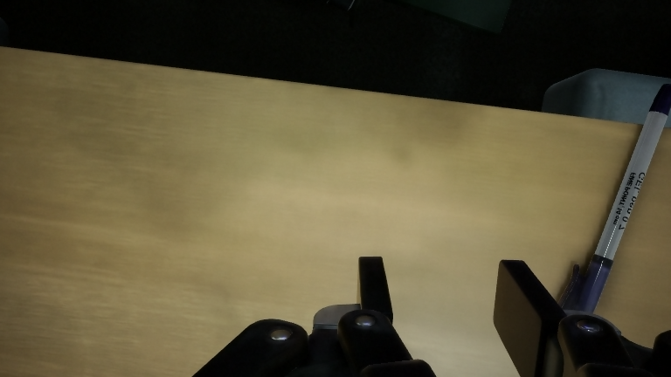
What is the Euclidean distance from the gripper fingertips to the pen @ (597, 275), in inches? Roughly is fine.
Approximately 5 inches.

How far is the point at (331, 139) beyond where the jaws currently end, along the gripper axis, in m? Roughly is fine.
Approximately 0.12 metres.

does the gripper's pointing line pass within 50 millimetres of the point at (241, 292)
Nope.

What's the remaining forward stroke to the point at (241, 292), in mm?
Approximately 97 millimetres.

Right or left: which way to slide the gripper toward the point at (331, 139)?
Left.

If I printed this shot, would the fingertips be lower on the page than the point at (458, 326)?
Nope.

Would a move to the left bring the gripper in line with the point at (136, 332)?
Yep.

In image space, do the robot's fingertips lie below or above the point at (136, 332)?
Above.

